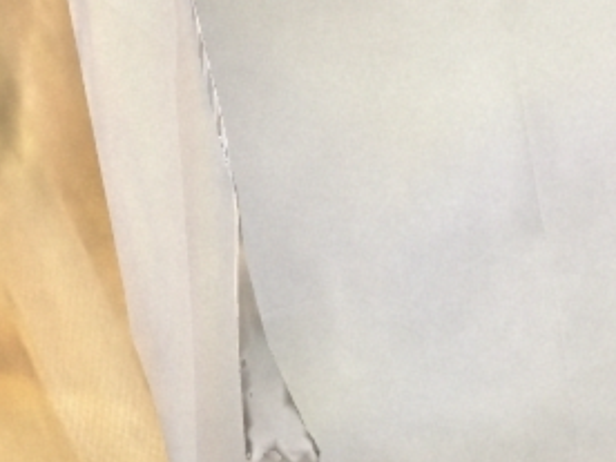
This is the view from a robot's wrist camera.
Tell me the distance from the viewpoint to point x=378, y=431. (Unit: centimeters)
About 41.8 cm.
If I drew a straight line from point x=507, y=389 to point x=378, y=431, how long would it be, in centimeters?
Around 3.8 cm, point to point.
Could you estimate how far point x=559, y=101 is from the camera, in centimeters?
Maybe 40.9 cm.
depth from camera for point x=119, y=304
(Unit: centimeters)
42.4 cm.
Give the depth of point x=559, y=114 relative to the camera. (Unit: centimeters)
40.9 cm.
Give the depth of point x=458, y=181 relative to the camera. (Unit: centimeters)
Depth: 40.8 cm.
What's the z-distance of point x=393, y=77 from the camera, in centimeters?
I'd estimate 39.6 cm.
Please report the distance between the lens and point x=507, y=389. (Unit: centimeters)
Point x=507, y=389 sits about 42.4 cm away.
